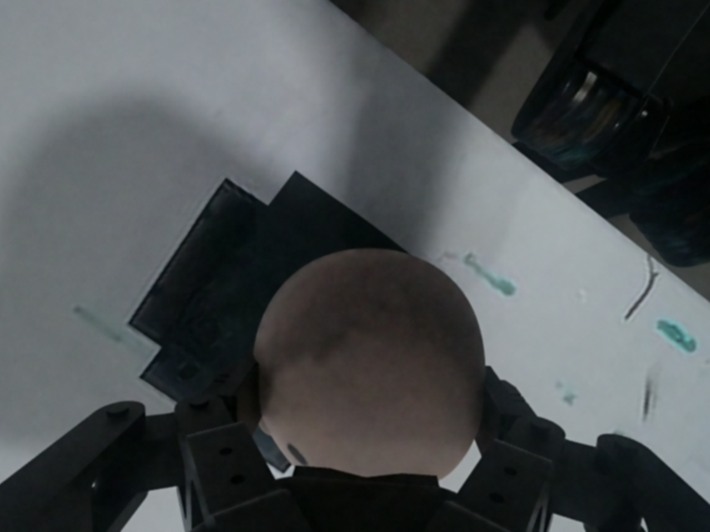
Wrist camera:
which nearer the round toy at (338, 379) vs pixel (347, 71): The round toy at (338, 379)
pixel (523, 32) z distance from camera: 35 inches
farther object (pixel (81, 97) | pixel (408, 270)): Pixel (81, 97)
